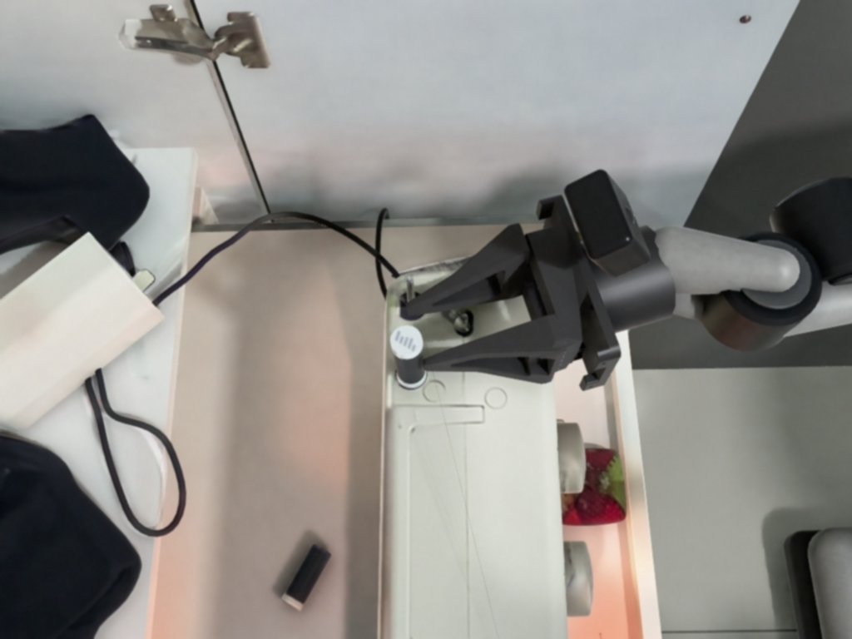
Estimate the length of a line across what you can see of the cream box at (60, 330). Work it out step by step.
Real size ~ 9.4 cm
Opposite edges: (22, 282), (94, 373)
Size in the image = sqrt((94 - 22)**2 + (373 - 282)**2) = 116 px
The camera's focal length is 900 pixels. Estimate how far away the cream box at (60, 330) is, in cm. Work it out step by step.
Distance = focal length * real size / size in the image = 900 * 9.4 / 116 = 72.9 cm
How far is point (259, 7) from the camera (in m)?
0.672
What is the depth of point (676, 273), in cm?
50.4
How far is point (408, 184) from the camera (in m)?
0.905
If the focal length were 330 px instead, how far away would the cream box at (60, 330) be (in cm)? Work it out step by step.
Distance = focal length * real size / size in the image = 330 * 9.4 / 116 = 26.7 cm
